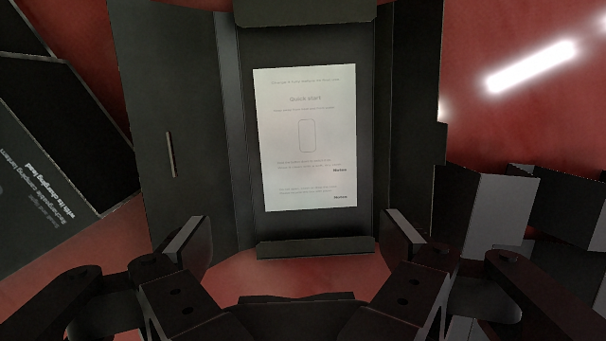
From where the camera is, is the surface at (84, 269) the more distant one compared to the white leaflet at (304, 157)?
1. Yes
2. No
2
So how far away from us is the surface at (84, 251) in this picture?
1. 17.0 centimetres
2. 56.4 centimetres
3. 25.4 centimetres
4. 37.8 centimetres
3
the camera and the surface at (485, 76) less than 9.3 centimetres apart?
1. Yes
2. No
2
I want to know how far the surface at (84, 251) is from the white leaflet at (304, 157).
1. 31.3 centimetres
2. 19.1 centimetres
2
